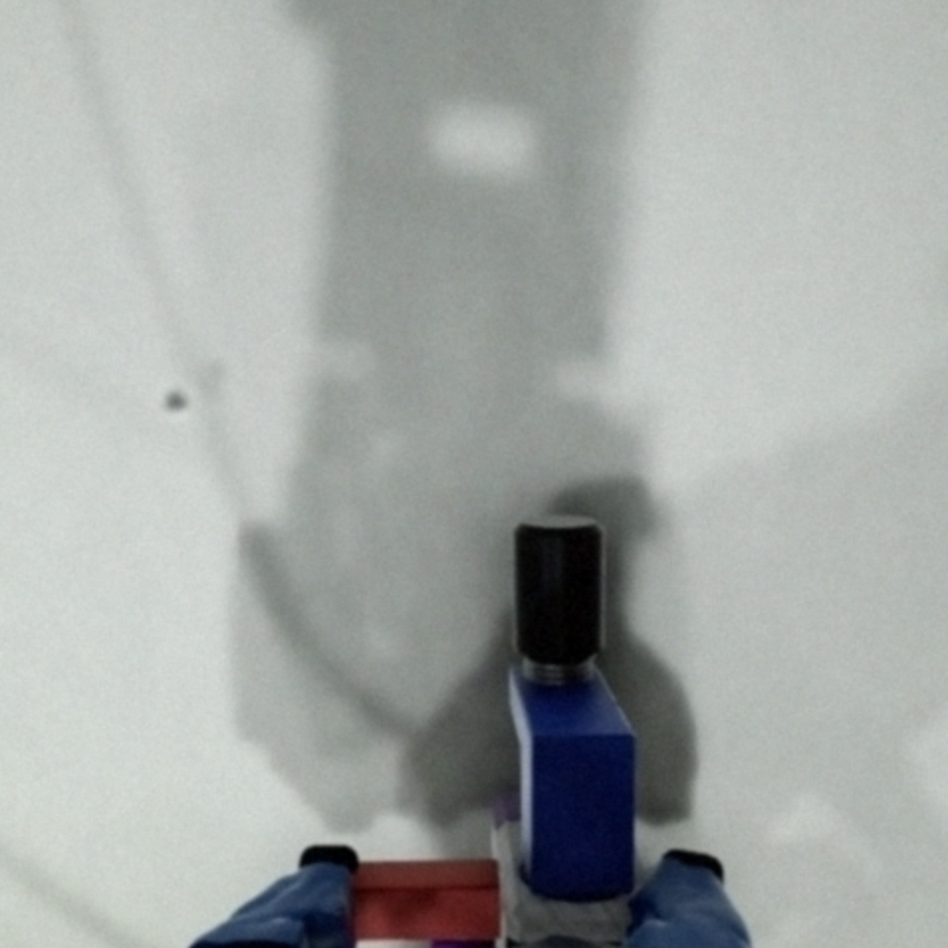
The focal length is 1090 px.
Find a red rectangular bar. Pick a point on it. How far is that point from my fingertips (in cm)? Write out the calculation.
Where the fingertips would meet: at (420, 891), depth ≈ 19.0 cm
Red rectangular bar: at (449, 887), depth ≈ 18.0 cm
Forward = object depth - fingertip depth = 18.0 - 19.0 = -1.0 cm
Right of the fingertips ≈ 0.5 cm
Down from the fingertips ≈ -0.4 cm
Straight-line distance = √(forward² + right² + down²) = √((-1.0)² + 0.5² + (-0.4)²) = 1.2 cm
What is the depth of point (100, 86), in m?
0.192
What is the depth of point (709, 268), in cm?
19.7
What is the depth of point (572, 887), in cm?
16.8
